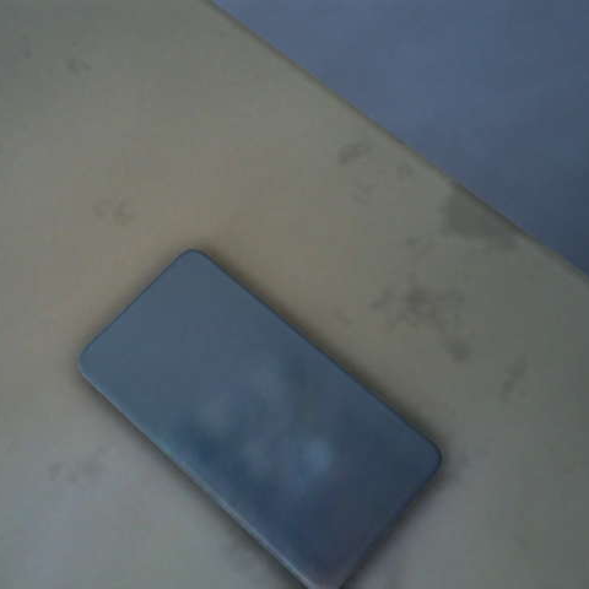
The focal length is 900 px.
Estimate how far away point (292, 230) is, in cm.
45.5
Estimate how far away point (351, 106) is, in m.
0.482
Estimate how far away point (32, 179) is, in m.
0.478
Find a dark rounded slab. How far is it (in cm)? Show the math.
Pixel: (313, 475)
Opposite edges: (137, 294), (387, 530)
Apparent span = sqrt((387 - 137)^2 + (530 - 294)^2) = 344 px
Actual span: about 15.7 cm
Distance from the camera = focal length * actual span / apparent span = 900 * 15.7 / 344 = 41.1 cm
